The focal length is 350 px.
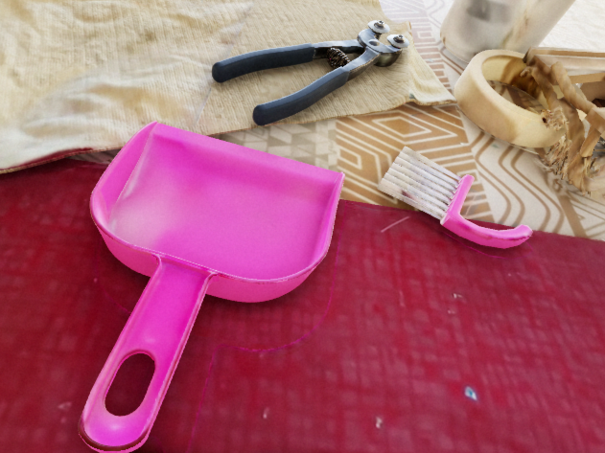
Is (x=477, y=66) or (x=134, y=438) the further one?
(x=477, y=66)

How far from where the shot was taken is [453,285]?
0.221 metres

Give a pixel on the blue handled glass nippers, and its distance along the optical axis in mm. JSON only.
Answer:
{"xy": [382, 54], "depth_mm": 326}

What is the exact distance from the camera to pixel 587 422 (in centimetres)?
19.3

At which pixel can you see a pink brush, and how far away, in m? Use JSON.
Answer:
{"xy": [445, 207], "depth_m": 0.246}

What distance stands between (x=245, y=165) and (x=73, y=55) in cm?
16.9

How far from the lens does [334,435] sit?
15.7 centimetres

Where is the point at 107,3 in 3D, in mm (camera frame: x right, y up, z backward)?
(-176, 197, -303)

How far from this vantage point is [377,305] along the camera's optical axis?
201mm

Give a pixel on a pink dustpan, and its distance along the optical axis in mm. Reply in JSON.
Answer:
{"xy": [242, 229], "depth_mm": 204}

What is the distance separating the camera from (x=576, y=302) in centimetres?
23.7

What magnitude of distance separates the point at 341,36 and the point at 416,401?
1.052ft

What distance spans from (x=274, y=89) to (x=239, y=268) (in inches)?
6.45

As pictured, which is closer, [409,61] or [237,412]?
[237,412]

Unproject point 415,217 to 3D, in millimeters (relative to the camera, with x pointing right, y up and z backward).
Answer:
(72, 4, -246)

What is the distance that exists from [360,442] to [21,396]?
0.495 ft

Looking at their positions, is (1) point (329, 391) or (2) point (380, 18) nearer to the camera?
(1) point (329, 391)

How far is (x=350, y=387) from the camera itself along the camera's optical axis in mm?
171

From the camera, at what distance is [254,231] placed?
0.205m

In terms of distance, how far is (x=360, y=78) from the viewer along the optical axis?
1.054ft
